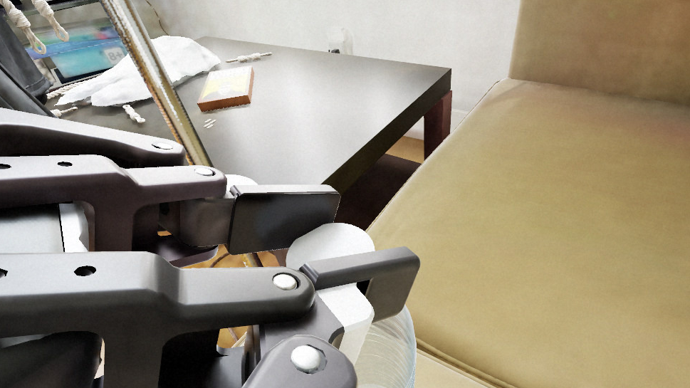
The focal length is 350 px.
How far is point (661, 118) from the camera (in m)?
0.567
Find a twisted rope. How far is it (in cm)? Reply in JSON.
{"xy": [18, 17], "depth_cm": 43.7}
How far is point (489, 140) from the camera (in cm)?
56.6
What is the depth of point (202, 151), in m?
0.410
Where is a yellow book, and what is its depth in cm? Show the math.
Position in the image: (221, 92)
Edges: (201, 92), (253, 84)
Size in pixels = sqrt((253 - 201)^2 + (92 - 84)^2) = 53 px
Physical size ≈ 11.3 cm
Depth = focal length * physical size / size in pixels = 350 * 11.3 / 53 = 74.6 cm
